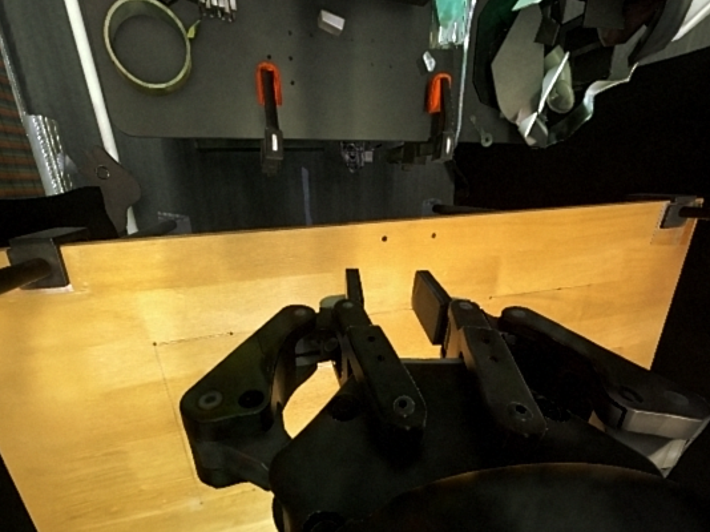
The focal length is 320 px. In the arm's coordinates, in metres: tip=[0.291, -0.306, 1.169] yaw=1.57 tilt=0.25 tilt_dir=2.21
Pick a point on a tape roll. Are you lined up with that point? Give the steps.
Tape roll: pixel (112, 21)
Spot straight below the gripper: (273, 199)
Error right in the image ~ -0.201 m
Error up in the image ~ 0.208 m
Image right, in the arm's axes = (cos(yaw), sin(yaw)) = (cos(1.57), sin(1.57)) = (0.001, 1.000)
Image up, in the arm's axes = (-sin(yaw), cos(yaw)) = (-1.000, 0.001)
Move = error right * image right + error up * image up = -0.201 * (0.001, 1.000) + 0.208 * (-1.000, 0.001) = (-0.208, -0.201) m
Target = tip + move = (0.291, -0.306) + (-0.208, -0.201) = (0.083, -0.507) m
Length of the move = sqrt((-0.208)**2 + (-0.201)**2) = 0.289 m
Lined up (within 0.02 m)? 0.289 >= 0.02, so no
